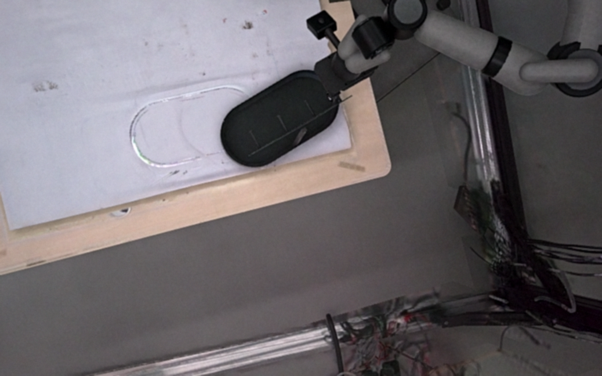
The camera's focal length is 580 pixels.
the surface at 185,233 vs the black peg stand at 286,124 nearer: the black peg stand at 286,124
measured depth of the surface at 367,225: 2.1 m
the surface at 507,19 depth estimate: 2.2 m
